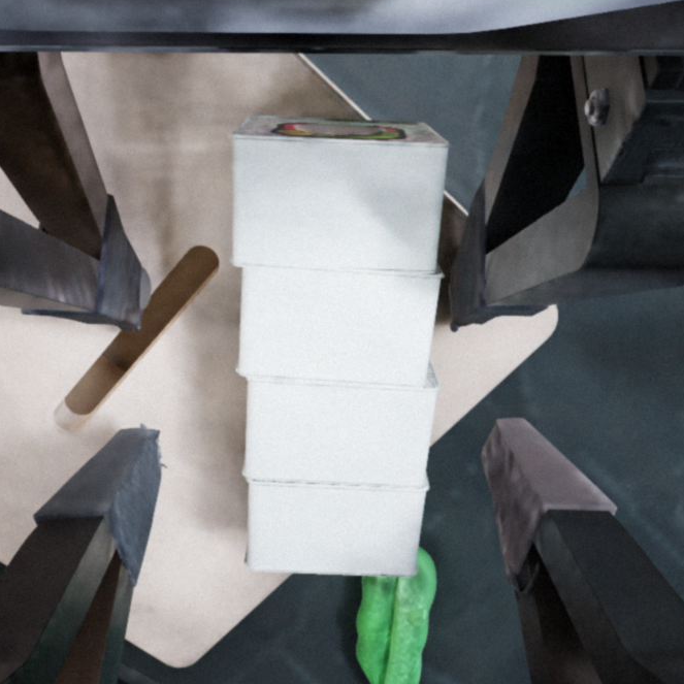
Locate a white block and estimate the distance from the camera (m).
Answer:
(382, 194), 0.122 m

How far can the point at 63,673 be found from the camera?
122 millimetres

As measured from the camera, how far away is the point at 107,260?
13.5cm

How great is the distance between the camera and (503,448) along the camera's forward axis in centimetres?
13.7

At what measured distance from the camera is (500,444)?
13.9 cm

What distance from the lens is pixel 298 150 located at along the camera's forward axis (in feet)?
0.39

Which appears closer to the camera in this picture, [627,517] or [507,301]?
[507,301]

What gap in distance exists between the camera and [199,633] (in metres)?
0.20

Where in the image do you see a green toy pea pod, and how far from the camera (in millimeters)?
(387,611), 312 millimeters

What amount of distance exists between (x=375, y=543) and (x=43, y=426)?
3.46 inches

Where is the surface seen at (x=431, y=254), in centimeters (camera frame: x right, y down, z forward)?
(1.6, -1.5, 12.7)

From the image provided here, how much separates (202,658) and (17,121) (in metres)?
0.30

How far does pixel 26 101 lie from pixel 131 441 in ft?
0.21

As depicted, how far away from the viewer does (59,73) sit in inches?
4.50

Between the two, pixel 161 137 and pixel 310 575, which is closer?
pixel 161 137

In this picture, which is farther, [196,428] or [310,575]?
[310,575]

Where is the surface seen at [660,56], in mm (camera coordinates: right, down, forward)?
(31, -28, 71)

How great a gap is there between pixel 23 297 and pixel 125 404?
74 millimetres

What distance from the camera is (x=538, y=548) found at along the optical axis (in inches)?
4.93
